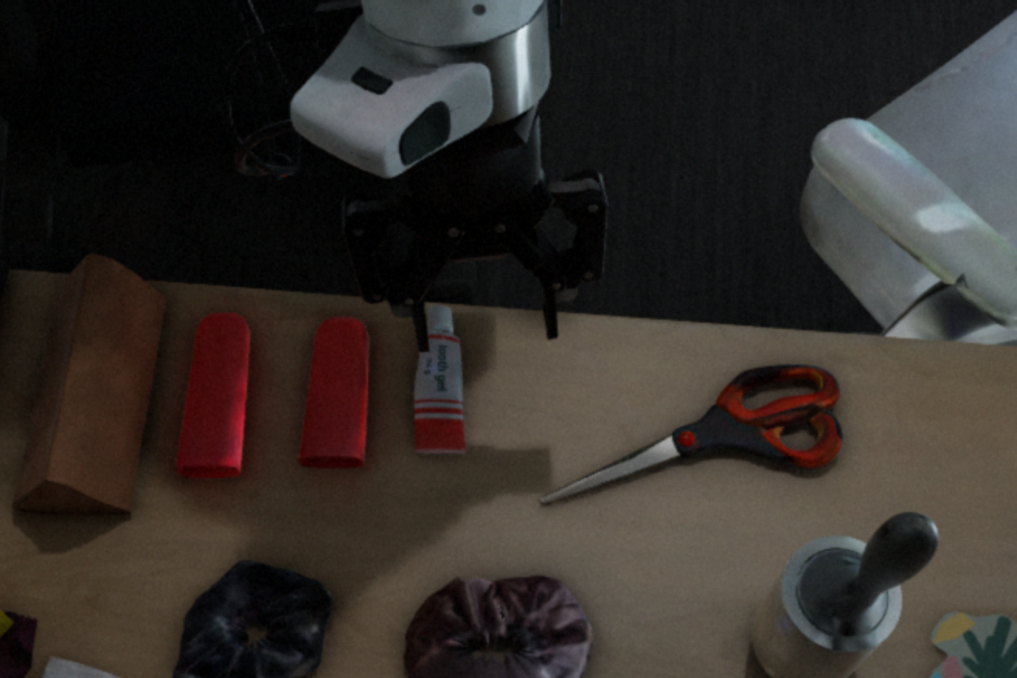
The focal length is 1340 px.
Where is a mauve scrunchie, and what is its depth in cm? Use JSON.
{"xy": [536, 627], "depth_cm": 82.0}
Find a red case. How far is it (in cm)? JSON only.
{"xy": [347, 374], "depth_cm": 88.7}
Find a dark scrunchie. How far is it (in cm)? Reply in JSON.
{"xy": [224, 666], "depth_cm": 80.6}
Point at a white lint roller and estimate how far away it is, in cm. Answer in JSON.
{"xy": [825, 622], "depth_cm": 72.5}
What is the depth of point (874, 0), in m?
2.021
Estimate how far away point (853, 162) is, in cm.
109.2
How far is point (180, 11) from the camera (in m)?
1.735
